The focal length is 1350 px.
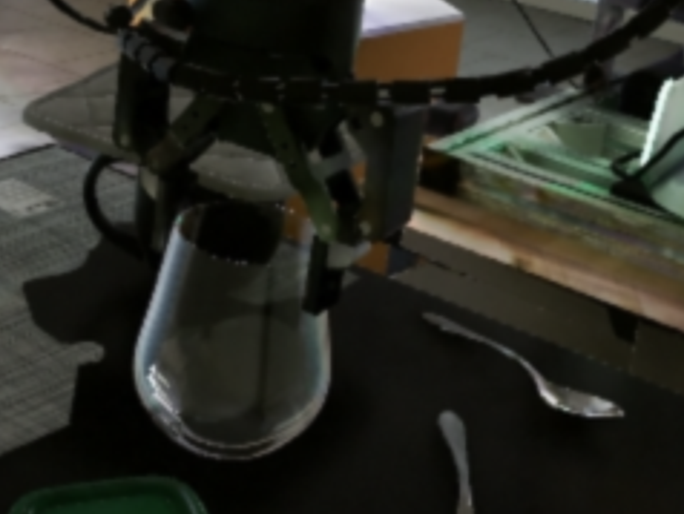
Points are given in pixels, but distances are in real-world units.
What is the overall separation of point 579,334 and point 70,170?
0.441 meters

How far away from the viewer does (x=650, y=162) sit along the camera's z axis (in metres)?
1.084

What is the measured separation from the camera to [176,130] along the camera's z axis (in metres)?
0.587

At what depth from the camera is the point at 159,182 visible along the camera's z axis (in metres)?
0.610

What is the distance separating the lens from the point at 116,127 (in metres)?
0.611

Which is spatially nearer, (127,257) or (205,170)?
(205,170)

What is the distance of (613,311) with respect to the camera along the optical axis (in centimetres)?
109.8

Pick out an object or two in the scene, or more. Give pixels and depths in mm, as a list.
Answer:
- spoon (579, 406): 839 mm
- clear glass cup (222, 343): 586 mm

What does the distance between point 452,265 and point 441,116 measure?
0.147 m

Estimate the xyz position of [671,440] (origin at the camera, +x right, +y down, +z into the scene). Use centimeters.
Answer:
(19.7, 11.0, 81.9)

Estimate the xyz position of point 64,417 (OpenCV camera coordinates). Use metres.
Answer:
(-0.157, 0.091, 0.770)

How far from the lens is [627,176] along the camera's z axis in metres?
1.118

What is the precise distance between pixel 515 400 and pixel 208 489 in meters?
0.218

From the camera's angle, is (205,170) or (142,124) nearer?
(142,124)

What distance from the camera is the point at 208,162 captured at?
82.0cm

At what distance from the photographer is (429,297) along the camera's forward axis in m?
0.961

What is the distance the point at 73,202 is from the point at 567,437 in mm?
442
